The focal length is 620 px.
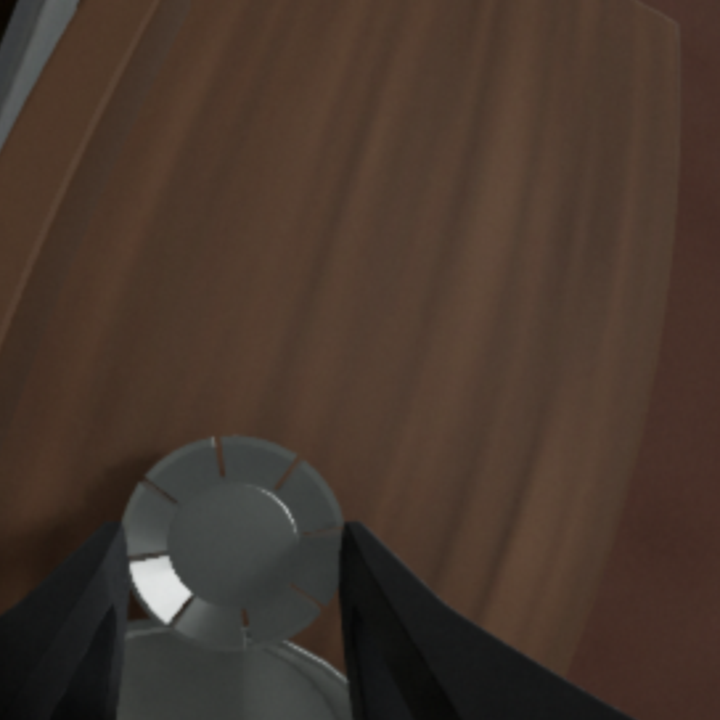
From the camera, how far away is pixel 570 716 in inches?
2.03

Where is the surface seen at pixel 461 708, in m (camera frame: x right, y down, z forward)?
(0.011, 0.034, 0.054)

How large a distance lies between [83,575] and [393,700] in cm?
5.1

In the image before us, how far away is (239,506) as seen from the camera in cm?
11.0

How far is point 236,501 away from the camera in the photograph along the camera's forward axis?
0.361 ft

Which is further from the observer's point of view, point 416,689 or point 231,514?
point 231,514

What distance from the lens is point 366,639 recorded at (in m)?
0.096

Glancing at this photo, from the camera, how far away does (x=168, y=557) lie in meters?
0.106

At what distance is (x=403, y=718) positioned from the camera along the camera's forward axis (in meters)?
0.088

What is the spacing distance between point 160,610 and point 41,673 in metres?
0.049

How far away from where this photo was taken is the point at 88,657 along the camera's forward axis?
0.085 metres

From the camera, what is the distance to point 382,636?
7.9cm

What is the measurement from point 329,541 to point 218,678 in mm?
63

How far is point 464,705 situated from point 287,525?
6.1 cm

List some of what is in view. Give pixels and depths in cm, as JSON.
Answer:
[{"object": "round light grey disc", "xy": [252, 530], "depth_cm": 11.0}]

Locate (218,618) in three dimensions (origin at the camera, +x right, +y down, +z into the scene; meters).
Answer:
(-0.024, 0.048, 0.106)
